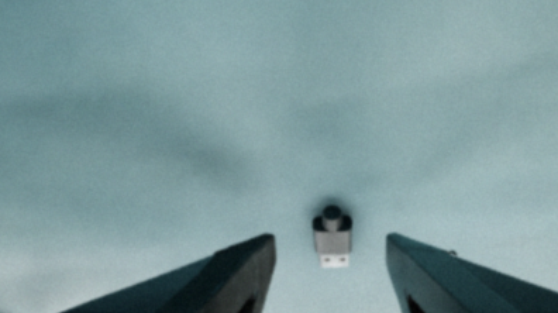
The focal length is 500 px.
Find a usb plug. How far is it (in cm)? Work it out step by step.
Pixel: (337, 236)
Edges: (312, 237), (352, 234)
Size in pixels = sqrt((352 - 312)**2 + (237 - 234)**2) = 40 px
Real size ~ 1.4 cm
Distance from the camera = focal length * real size / size in pixels = 500 * 1.4 / 40 = 17.5 cm
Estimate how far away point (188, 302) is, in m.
0.097
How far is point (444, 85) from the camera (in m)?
0.131
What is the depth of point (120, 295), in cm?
10.1
